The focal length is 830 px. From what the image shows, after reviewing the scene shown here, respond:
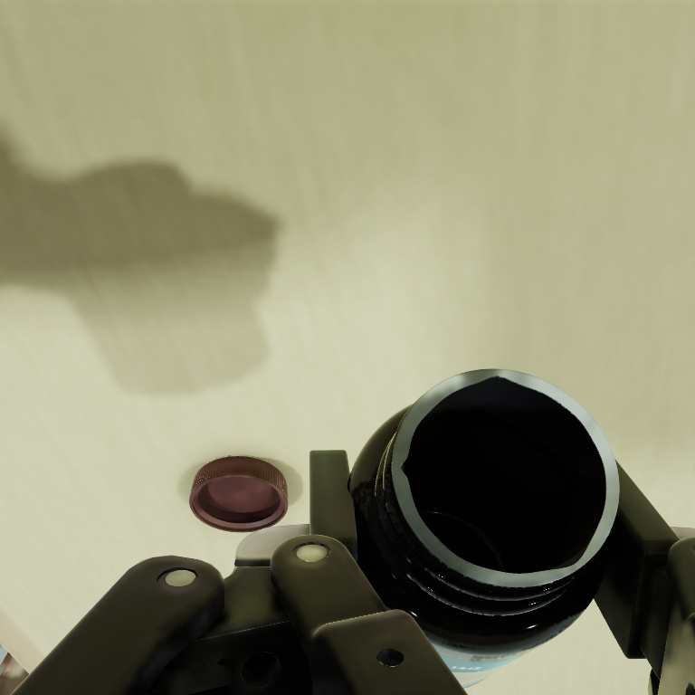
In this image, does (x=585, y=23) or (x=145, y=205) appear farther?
(x=145, y=205)

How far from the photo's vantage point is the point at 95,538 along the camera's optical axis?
38.4cm

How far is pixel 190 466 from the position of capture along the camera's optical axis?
0.348 metres

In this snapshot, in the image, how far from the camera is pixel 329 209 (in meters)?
0.259

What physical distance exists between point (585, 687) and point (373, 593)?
46.1cm

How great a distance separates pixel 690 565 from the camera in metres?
0.120

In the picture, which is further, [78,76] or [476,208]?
[476,208]

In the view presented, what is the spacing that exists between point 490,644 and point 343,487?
36 millimetres

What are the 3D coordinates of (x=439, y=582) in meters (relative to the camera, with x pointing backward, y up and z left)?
(-0.129, -0.037, -0.014)

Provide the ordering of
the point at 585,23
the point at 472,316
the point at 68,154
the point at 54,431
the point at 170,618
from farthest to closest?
the point at 54,431, the point at 472,316, the point at 68,154, the point at 585,23, the point at 170,618

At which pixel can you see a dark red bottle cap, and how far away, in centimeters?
(231, 490), 35.7 centimeters

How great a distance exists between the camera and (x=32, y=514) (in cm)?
36.9

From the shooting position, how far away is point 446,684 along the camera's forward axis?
0.087 metres

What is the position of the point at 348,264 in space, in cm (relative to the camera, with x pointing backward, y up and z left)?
(-27.4, 2.7, 0.0)

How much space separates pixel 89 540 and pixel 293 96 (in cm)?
24.6

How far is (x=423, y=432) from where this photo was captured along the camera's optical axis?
0.142 meters

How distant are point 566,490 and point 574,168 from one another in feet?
0.445

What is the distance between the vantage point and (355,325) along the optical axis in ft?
0.963
